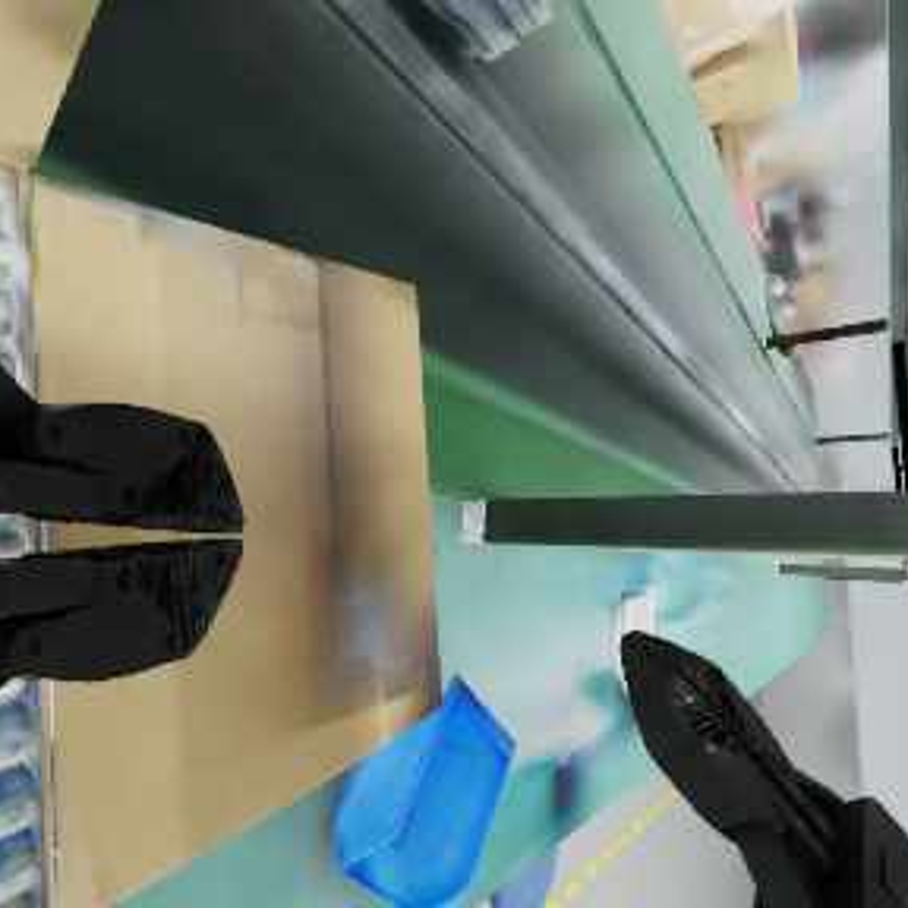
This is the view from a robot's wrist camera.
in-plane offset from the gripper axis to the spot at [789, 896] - Right 205 millimeters / down 150 millimeters
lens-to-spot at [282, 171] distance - 449 millimeters
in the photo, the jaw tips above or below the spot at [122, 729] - Above
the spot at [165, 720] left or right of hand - Left
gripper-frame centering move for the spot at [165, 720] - Left 28 millimeters / down 63 millimeters
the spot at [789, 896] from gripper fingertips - 272 millimeters
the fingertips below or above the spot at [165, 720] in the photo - Above
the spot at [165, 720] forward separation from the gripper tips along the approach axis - 15 millimeters
